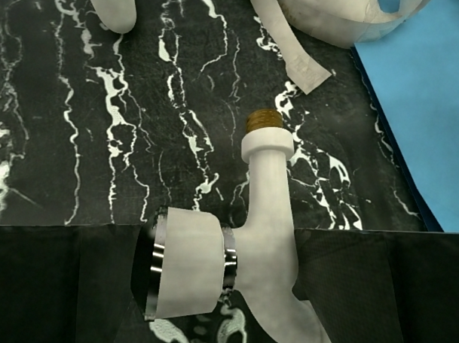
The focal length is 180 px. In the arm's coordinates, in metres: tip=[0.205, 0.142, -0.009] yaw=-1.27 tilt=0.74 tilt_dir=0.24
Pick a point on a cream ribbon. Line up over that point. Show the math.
Cream ribbon: at (279, 7)
Where the gripper would land: (212, 222)
Error right in the image ~ 0.069 m
Error up in the image ~ 0.216 m
Image right, in the arm's axes = (cos(yaw), sin(yaw)) = (cos(-1.27), sin(-1.27)) = (0.296, -0.955)
Image up, in the arm's axes = (-sin(yaw), cos(yaw)) = (0.955, 0.296)
Move = error right * image right + error up * image up = 0.069 * (0.296, -0.955) + 0.216 * (0.955, 0.296) = (0.227, -0.002) m
Target = tip + move = (0.205, 0.142) + (0.227, -0.002) = (0.432, 0.140) m
Distance to move = sqrt(0.227**2 + (-0.002)**2) = 0.227 m
Lined up already (within 0.02 m)? 0.227 >= 0.02, so no
